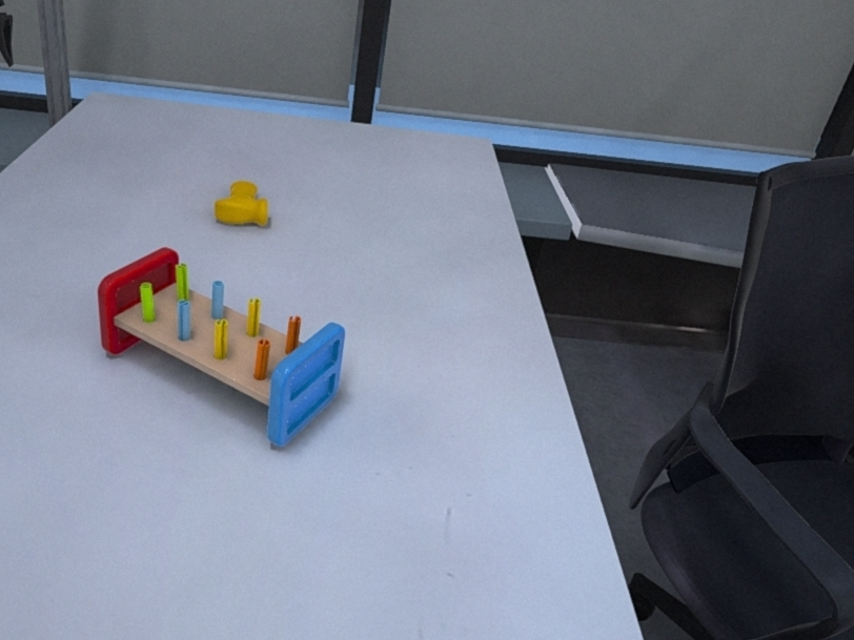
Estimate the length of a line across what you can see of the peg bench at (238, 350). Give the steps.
Physical size ≈ 26.2 cm
Edges: (101, 281), (334, 398)
Size in the image = √((334 - 101)² + (398 - 281)²) = 261 px
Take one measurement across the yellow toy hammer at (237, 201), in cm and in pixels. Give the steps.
Physical size ≈ 7.5 cm
Edges: (215, 200), (268, 204)
Size in the image = √((268 - 215)² + (204 - 200)²) = 53 px
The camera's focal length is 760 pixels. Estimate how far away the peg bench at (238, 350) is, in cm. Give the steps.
Distance from the camera = focal length · physical size / size in the image = 760 · 26.2 / 261 = 76.3 cm
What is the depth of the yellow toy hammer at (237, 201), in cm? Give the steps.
Distance from the camera = focal length · physical size / size in the image = 760 · 7.5 / 53 = 107.5 cm
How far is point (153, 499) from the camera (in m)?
0.648
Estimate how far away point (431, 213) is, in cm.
118.7
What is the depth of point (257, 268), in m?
0.992
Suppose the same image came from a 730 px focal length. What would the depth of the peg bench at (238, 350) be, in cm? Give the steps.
Distance from the camera = focal length · physical size / size in the image = 730 · 26.2 / 261 = 73.3 cm
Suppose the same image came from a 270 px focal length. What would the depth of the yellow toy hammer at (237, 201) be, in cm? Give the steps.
Distance from the camera = focal length · physical size / size in the image = 270 · 7.5 / 53 = 38.2 cm
